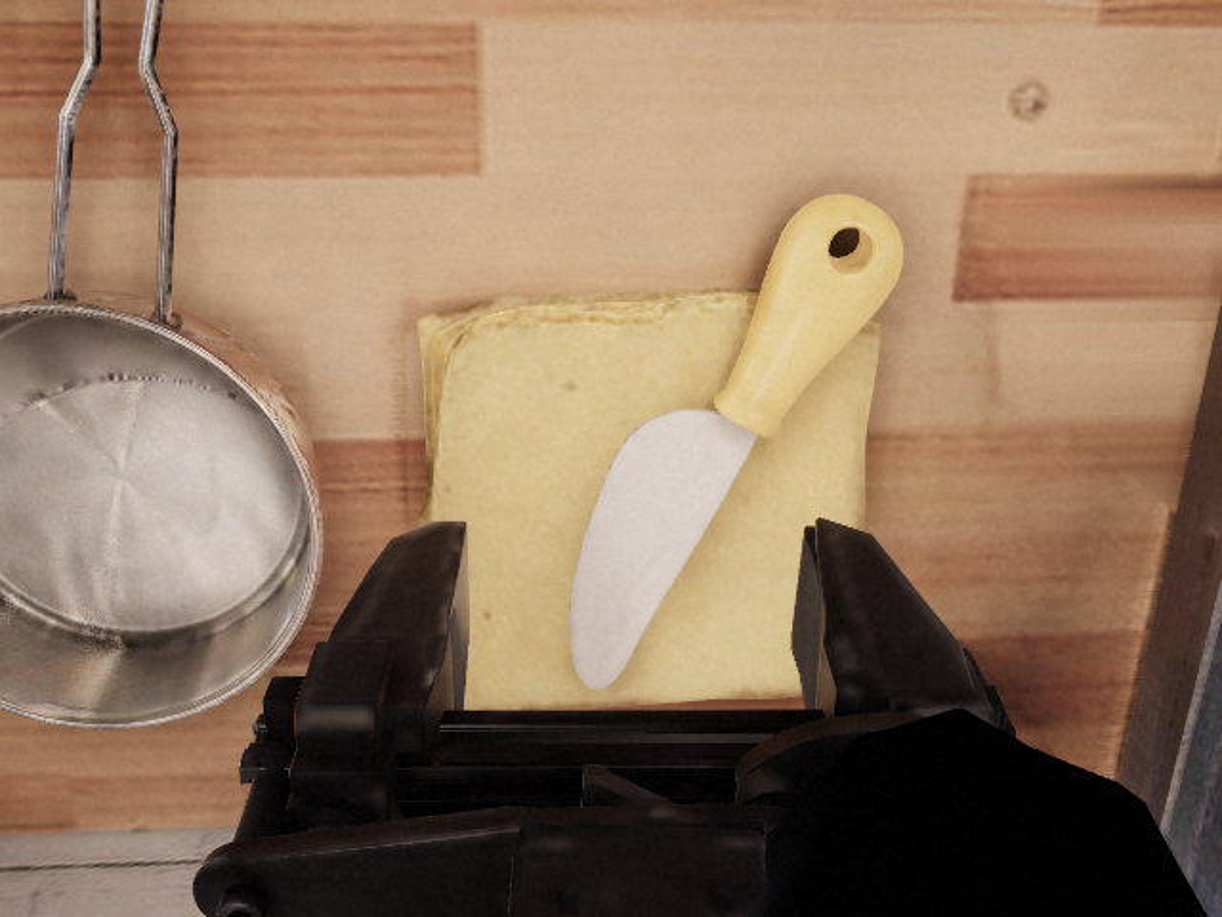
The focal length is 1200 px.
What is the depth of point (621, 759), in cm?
15.1
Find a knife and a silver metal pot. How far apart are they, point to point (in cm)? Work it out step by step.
Knife: pixel (648, 474), depth: about 28.0 cm
Silver metal pot: pixel (176, 486), depth: about 28.4 cm
Offset across the image: about 11.1 cm
Depth offset = 28.4 - 28.0 = 0.4 cm
Straight-line distance = sqrt(offset across the image^2 + depth offset^2) = sqrt(11.1^2 + 0.4^2) = 11.1 cm
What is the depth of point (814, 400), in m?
0.281
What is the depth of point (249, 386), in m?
0.246
